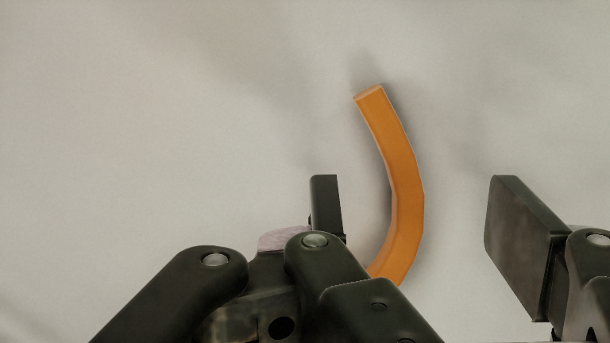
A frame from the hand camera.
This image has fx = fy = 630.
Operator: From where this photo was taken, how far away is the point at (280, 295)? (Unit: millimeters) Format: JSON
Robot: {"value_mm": 117}
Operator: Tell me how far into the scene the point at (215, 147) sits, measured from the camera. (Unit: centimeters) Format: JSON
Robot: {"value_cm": 18.3}
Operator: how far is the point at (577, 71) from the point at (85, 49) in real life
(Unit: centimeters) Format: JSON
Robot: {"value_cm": 13.9}
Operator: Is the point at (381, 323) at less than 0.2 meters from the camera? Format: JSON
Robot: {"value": true}
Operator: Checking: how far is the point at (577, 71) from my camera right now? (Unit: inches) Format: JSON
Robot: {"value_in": 7.1}
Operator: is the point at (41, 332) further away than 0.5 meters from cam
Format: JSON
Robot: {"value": false}
